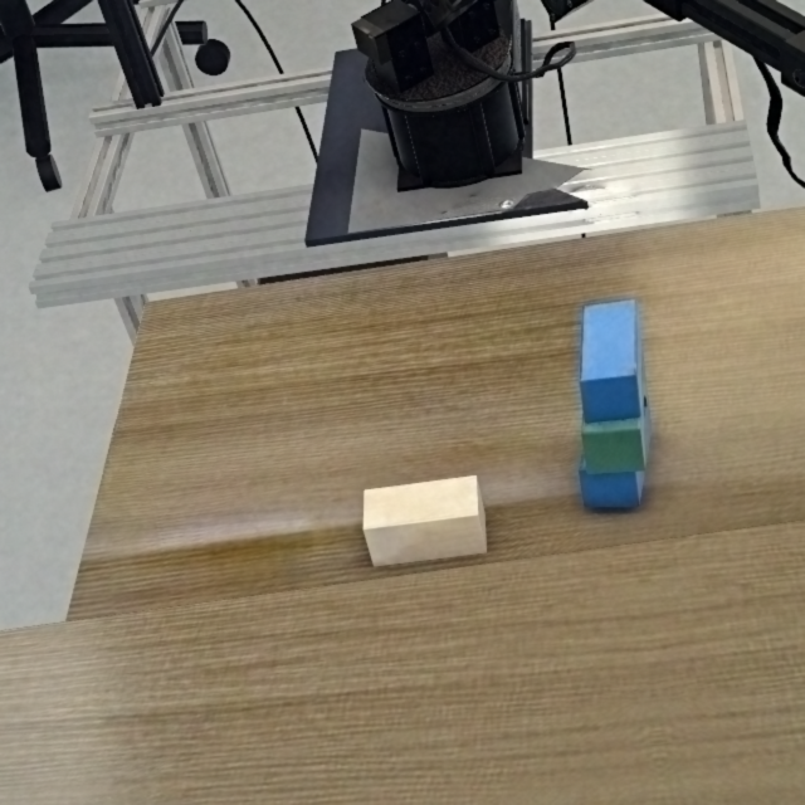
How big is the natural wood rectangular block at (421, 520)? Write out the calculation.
Physical size ≈ 6.4 cm
Endpoints: (363, 528), (485, 513)
Size in the image = √((485 - 363)² + (528 - 513)²) = 123 px
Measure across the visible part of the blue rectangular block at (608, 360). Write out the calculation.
Physical size ≈ 3.1 cm
Endpoints: (580, 360), (641, 360)
Size in the image = 641 - 580 = 61 px
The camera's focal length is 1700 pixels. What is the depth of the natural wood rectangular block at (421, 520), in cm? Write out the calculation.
Depth = focal length × physical size / size in the image = 1700 × 6.4 / 123 = 88.5 cm
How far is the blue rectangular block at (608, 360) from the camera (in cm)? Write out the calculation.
Depth = focal length × physical size / size in the image = 1700 × 3.1 / 61 = 86.4 cm
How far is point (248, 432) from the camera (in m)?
1.01
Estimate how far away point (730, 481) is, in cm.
89.4
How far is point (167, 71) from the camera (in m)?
1.55
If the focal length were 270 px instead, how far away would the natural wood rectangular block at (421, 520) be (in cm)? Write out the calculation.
Depth = focal length × physical size / size in the image = 270 × 6.4 / 123 = 14.0 cm
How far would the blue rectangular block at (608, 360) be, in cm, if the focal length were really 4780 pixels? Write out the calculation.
Depth = focal length × physical size / size in the image = 4780 × 3.1 / 61 = 242.9 cm
